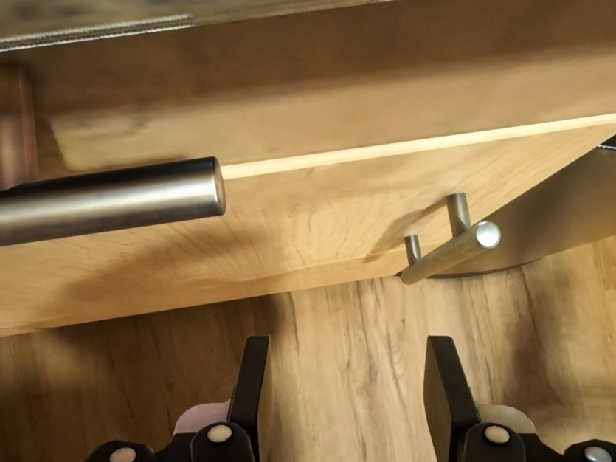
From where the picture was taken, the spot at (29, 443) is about 0.83 m away.
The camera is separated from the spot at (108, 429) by 0.83 m.
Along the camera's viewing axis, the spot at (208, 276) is 0.45 m out.
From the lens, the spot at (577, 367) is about 0.84 m away.
